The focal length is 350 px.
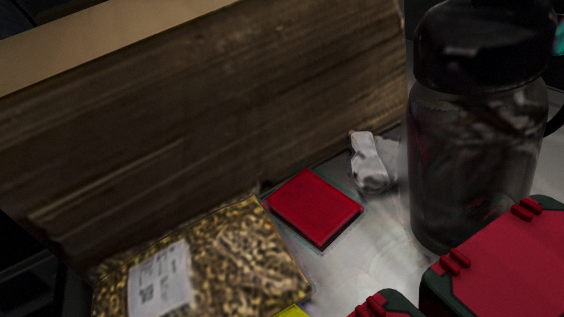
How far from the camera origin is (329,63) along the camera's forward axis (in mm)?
428

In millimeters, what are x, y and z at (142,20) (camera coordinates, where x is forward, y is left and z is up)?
(391, 157, 156)

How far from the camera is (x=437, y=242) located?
32.8 cm

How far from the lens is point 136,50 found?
1.071 ft

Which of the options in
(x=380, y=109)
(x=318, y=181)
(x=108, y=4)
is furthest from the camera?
(x=108, y=4)

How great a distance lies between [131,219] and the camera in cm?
39.9

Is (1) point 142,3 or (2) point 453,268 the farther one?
(1) point 142,3

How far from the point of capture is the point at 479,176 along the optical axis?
0.259 m

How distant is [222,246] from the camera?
386 millimetres

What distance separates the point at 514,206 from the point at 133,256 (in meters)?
0.395

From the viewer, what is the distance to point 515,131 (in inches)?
9.26

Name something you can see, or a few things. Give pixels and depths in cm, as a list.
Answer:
- red flat block [314, 201]: 43.2 cm

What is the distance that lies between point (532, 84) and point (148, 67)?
31.7cm

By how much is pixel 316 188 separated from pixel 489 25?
0.280m

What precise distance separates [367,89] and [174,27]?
265 mm

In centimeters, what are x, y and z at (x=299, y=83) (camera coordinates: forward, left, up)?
(42.1, -2.2, 9.1)

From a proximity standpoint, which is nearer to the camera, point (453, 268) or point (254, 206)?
point (453, 268)

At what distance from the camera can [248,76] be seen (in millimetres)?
386
